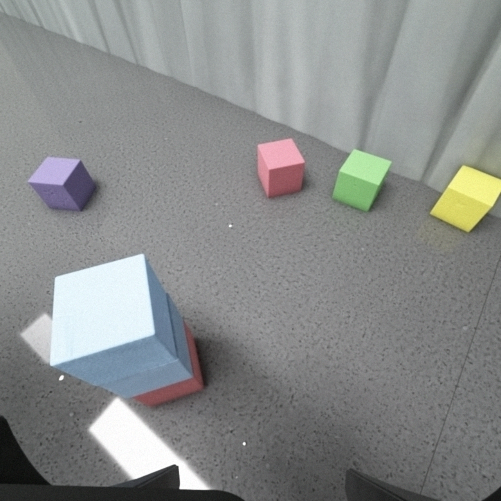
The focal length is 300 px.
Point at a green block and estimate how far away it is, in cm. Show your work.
Location: (373, 171)
Edge pixels: (350, 205), (370, 154)
Apparent size = √((370 − 350)² + (205 − 154)²) = 55 px
Real size ≈ 7.3 cm
Depth = focal length × real size / apparent size = 300 × 7.3 / 55 = 39.8 cm
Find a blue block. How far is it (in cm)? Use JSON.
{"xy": [119, 334], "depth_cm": 16.7}
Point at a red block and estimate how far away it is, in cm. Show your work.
Location: (281, 179)
Edge pixels: (276, 141), (286, 194)
Apparent size = √((286 − 276)² + (194 − 141)²) = 54 px
Real size ≈ 7.6 cm
Depth = focal length × real size / apparent size = 300 × 7.6 / 54 = 42.2 cm
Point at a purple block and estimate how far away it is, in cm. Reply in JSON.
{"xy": [54, 183], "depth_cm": 40.4}
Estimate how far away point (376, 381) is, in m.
0.304
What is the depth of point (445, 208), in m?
0.404
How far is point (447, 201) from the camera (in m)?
0.396
